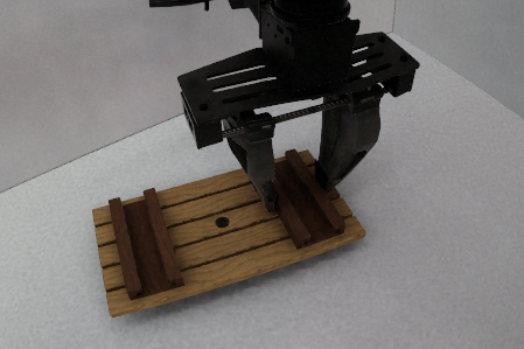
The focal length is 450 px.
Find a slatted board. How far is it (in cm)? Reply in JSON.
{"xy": [141, 270], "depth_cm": 29.8}
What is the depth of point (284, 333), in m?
0.286
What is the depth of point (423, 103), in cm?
44.1
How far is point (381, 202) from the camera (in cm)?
35.6
